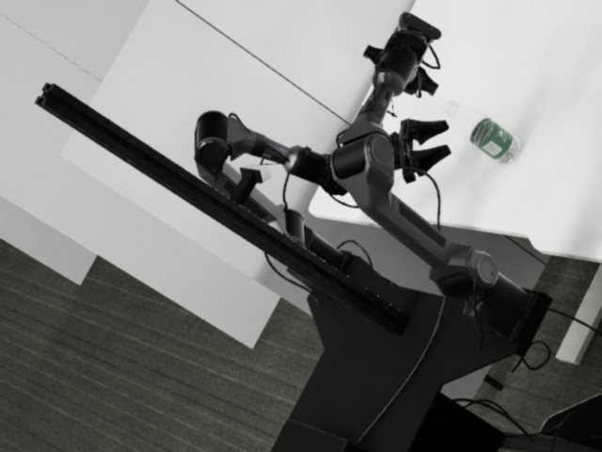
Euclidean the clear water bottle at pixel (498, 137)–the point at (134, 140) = 0.74 meters
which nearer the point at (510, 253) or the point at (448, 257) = the point at (448, 257)
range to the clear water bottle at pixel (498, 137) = 3.62 meters
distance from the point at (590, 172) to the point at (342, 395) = 0.63 meters
